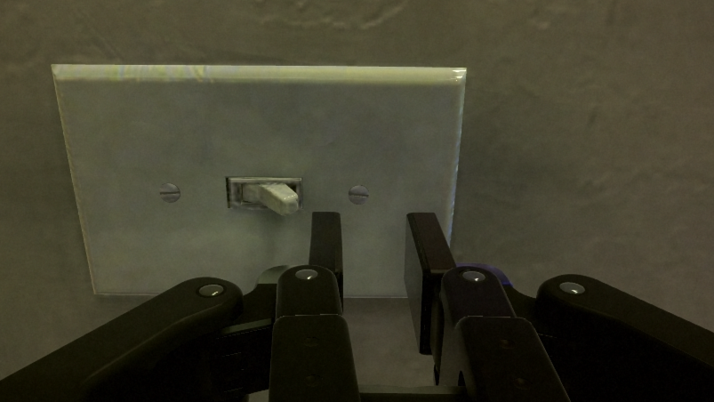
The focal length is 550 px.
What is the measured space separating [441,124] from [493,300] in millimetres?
78

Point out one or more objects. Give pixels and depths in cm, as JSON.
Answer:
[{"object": "light switch toggle", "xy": [254, 191], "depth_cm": 17.6}]

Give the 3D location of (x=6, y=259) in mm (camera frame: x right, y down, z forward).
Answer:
(-123, 20, 188)

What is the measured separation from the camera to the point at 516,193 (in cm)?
18.3

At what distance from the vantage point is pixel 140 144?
169 mm

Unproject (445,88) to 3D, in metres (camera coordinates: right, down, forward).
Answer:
(0.026, -0.033, 0.163)

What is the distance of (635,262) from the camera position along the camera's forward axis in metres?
0.194

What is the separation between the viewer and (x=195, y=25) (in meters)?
0.160

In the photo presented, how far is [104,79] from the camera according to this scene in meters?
0.160

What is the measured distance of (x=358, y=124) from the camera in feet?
0.551

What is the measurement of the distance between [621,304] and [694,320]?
13.0 cm

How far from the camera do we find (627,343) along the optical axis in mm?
94

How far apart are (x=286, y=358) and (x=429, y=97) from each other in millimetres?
107

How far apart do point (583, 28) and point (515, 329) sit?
11.3cm

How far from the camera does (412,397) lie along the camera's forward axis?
8.0 cm

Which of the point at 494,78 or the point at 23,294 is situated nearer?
the point at 494,78

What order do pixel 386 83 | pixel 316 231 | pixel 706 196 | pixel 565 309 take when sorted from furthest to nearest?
1. pixel 706 196
2. pixel 386 83
3. pixel 316 231
4. pixel 565 309

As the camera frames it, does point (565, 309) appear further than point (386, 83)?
No
